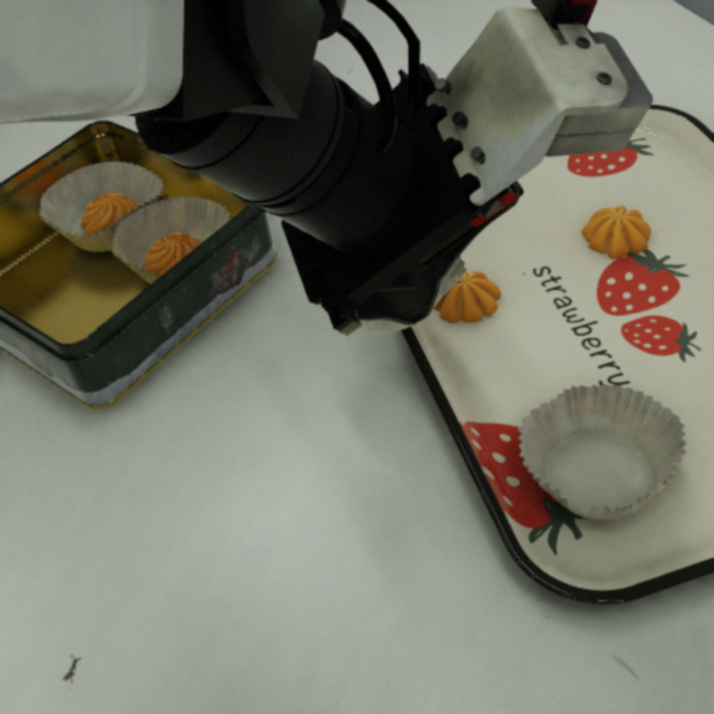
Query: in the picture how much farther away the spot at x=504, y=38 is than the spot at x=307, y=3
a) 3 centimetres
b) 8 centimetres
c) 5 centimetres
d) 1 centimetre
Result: b) 8 centimetres
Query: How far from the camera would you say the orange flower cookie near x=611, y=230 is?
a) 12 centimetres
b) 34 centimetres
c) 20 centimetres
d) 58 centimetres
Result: d) 58 centimetres
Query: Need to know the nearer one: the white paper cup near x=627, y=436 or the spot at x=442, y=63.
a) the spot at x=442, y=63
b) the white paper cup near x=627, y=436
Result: b) the white paper cup near x=627, y=436
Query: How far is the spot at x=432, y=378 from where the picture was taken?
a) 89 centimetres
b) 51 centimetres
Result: b) 51 centimetres
